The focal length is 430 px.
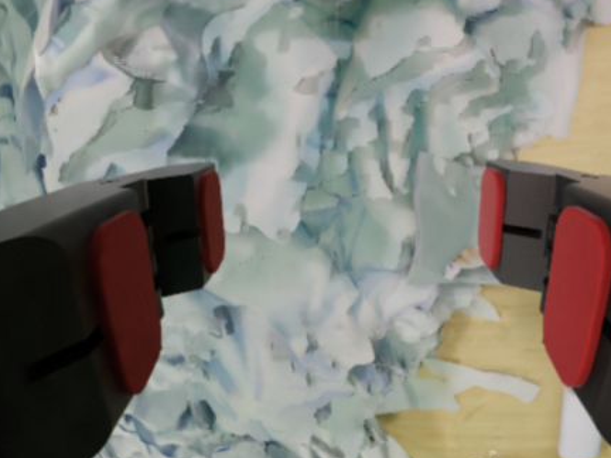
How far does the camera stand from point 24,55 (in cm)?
26.4

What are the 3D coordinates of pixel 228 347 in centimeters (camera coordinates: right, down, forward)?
(-6.5, 9.6, 34.6)

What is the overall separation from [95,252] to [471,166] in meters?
0.292

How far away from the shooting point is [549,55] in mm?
282

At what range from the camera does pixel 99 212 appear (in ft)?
0.246

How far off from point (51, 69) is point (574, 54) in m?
0.367

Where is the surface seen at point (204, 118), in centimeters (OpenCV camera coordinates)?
(-6.3, -6.9, 26.1)

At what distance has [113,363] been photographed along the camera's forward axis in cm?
7.1

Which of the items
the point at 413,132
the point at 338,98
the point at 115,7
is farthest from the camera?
the point at 413,132

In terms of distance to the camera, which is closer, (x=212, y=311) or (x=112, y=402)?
(x=112, y=402)

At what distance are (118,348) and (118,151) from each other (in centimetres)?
21.0

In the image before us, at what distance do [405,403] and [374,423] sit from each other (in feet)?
0.128

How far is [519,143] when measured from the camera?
1.027 ft

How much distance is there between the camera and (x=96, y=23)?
21.4 cm

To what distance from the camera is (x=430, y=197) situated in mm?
310

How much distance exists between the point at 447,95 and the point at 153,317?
0.848 feet

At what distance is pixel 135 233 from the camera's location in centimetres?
8.5

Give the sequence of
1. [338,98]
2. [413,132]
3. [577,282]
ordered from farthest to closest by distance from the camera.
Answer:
[413,132], [338,98], [577,282]

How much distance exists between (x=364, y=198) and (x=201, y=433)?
0.814 feet

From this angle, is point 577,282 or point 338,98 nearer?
point 577,282

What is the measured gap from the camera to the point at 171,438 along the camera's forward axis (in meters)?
0.353

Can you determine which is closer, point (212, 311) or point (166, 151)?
point (166, 151)

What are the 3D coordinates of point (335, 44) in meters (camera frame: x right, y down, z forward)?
(0.017, -0.115, 0.255)
